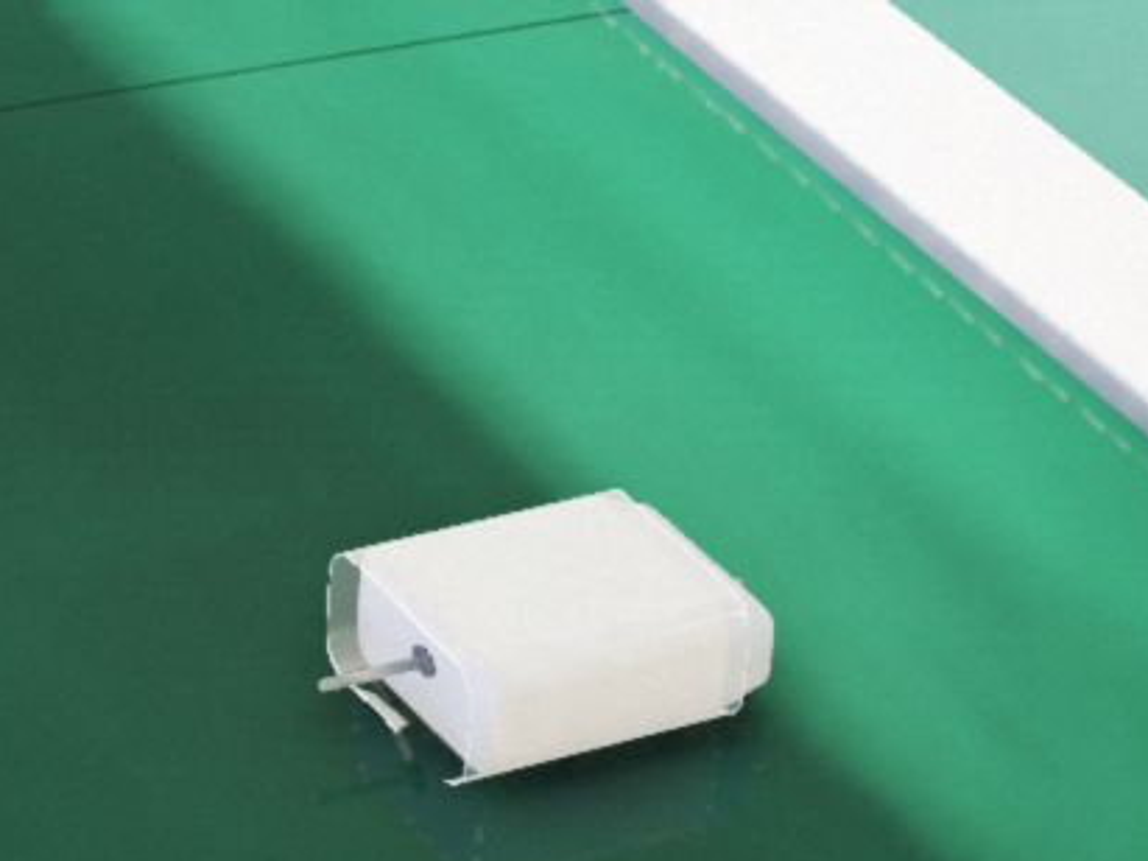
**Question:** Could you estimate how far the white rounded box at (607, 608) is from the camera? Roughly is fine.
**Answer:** The white rounded box at (607, 608) sits about 33 inches away.

